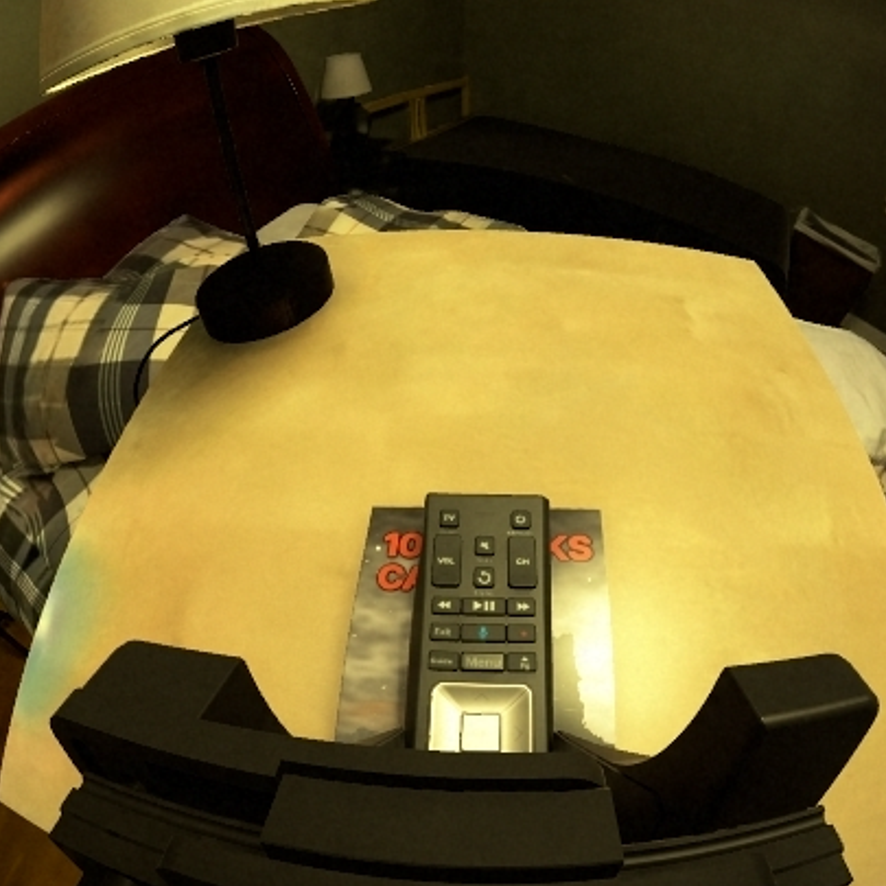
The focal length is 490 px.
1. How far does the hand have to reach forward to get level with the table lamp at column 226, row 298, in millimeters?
256 mm in the pointing direction.
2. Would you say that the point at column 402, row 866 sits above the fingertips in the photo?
No.
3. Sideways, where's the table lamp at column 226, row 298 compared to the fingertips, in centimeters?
My estimate is 20.4 cm left.
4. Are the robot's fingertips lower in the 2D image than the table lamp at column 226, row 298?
Yes.
